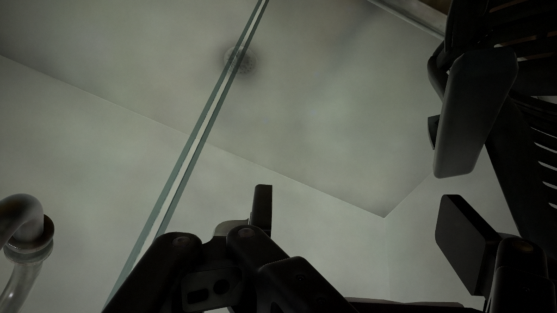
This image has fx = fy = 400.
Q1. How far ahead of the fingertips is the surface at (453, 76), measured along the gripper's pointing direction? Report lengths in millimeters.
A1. 162mm

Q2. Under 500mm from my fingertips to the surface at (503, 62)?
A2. Yes

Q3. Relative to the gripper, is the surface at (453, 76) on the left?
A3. No

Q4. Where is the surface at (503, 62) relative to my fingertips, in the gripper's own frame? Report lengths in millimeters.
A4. 133mm to the right / 44mm up / 150mm forward

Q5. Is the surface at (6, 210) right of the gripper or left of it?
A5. Left

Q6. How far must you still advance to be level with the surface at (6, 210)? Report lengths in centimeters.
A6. 5.0cm

